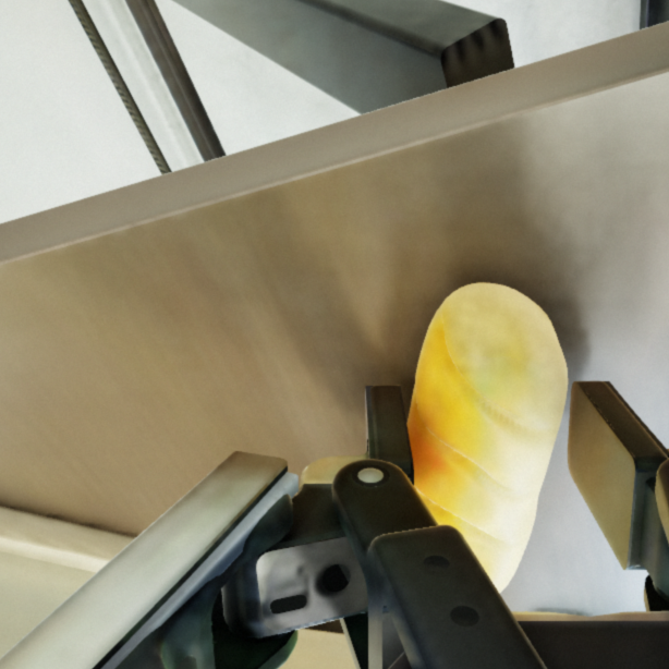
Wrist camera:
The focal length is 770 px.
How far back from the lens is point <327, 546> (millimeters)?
Approximately 117 millimeters

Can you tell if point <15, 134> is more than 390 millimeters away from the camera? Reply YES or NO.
YES

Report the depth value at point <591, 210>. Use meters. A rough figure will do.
Approximately 0.14 meters

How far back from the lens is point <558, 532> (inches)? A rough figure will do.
Approximately 8 inches

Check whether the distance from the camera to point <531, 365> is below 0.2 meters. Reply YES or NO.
YES

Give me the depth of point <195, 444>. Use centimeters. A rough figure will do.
Approximately 19 centimeters

